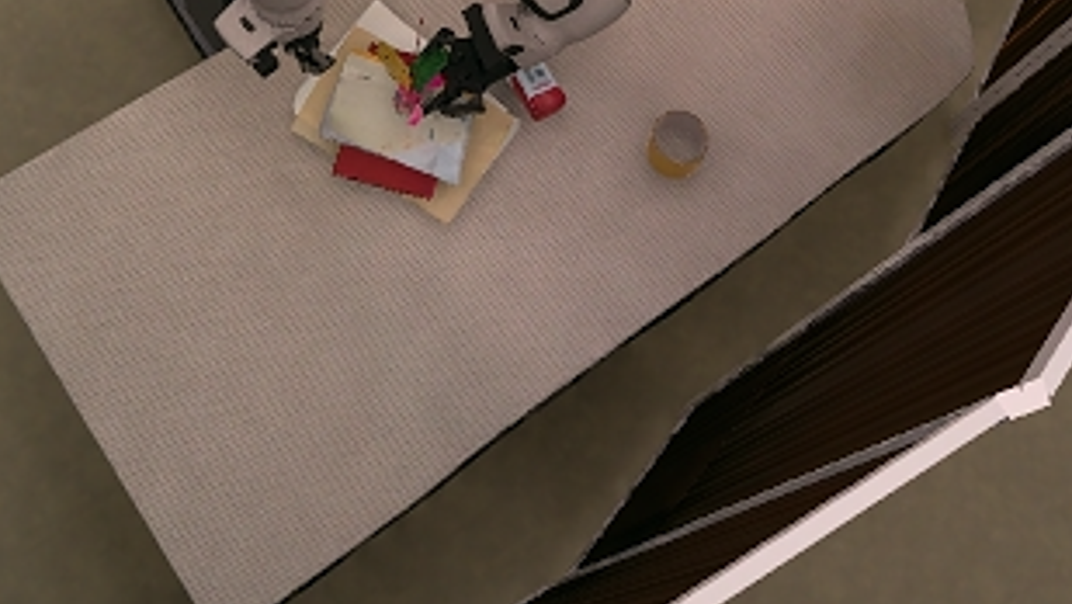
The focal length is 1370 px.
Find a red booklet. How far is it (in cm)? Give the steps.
Location: (348, 157)
Opposite edges: (336, 159), (432, 191)
Span in pixels = √((432 − 336)² + (191 − 159)²) = 101 px
Actual span ≈ 14.2 cm
Depth = focal length × actual span / span in pixels = 1370 × 14.2 / 101 = 192.6 cm
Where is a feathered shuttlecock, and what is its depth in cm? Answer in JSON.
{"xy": [428, 71], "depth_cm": 184.5}
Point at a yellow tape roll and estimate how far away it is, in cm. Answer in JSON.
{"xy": [653, 151], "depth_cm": 196.0}
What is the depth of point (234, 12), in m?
1.565
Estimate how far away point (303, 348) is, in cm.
183.0
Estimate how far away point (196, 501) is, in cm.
174.0
